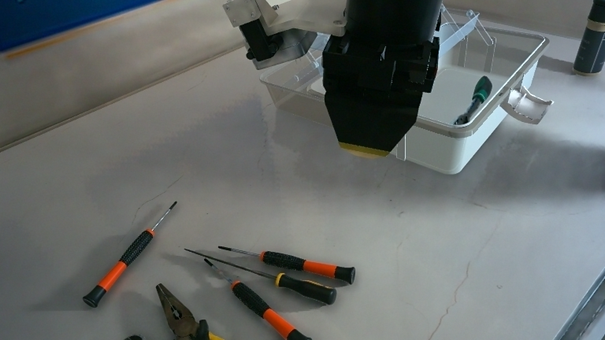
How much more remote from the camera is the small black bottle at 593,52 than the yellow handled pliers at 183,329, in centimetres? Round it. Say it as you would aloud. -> Twenty-two centimetres
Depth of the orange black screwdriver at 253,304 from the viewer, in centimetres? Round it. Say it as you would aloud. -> Thirty-six centimetres
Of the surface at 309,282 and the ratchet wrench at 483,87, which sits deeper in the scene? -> The ratchet wrench at 483,87
